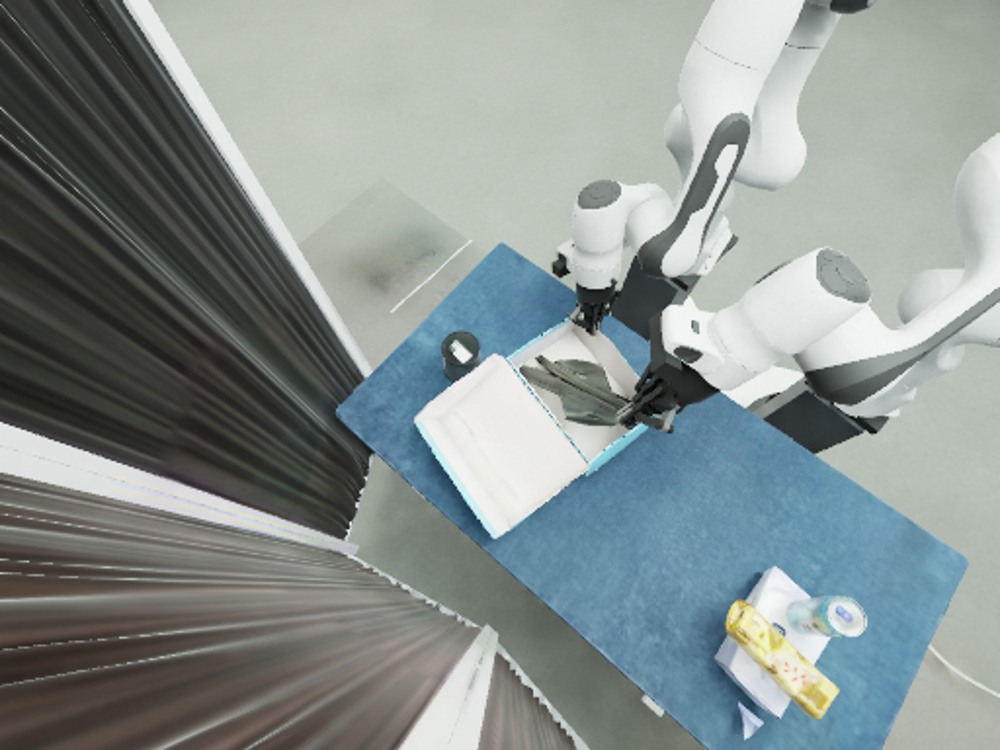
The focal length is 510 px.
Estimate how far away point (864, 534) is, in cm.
101.6
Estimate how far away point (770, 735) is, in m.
0.887
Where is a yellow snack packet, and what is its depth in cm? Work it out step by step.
Location: (817, 702)
Edge pixels: (764, 671), (791, 644)
Span in pixels = √((791 − 764)² + (671 − 644)²) = 38 px
Physical span ≈ 6.1 cm
Depth = focal length × physical span / span in pixels = 510 × 6.1 / 38 = 81.9 cm
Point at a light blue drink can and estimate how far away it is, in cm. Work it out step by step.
Location: (848, 618)
Edge pixels: (826, 596), (826, 636)
Span in pixels = 636 − 596 = 40 px
Physical span ≈ 6.2 cm
Depth = focal length × physical span / span in pixels = 510 × 6.2 / 40 = 79.0 cm
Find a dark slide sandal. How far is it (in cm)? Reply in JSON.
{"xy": [583, 411], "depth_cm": 101.8}
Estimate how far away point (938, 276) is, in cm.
79.0
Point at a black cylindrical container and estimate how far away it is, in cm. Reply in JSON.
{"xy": [461, 358], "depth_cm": 104.2}
